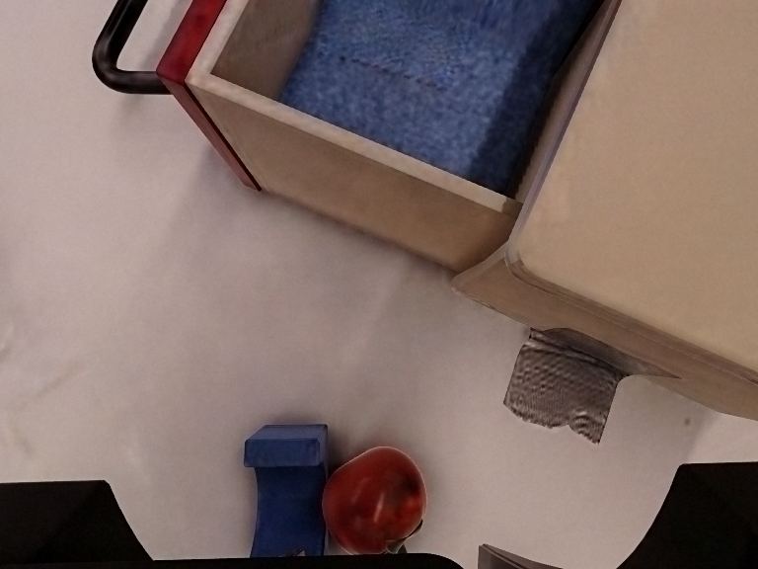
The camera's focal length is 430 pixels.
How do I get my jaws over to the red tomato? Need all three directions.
1.0 cm to the left, 0.7 cm up and 1.5 cm forward in the gripper frame.
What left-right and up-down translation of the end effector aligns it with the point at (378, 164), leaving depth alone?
0.4 cm to the left and 12.5 cm up.
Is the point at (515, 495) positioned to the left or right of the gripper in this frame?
Right, no doubt.
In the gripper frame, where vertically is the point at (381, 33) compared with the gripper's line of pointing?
Around 17.5 cm up, I think.
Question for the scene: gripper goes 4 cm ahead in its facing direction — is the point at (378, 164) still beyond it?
No.
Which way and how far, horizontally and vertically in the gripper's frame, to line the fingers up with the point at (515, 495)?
The in-plane displacement from the gripper axis to the point at (515, 495) amounts to 5.8 cm to the right and 2.0 cm down.
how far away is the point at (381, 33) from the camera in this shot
Looks like 17.5 cm.
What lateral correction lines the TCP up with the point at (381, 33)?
From here, 0.3 cm to the left.
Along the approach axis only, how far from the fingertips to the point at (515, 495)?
It's 4.8 cm.
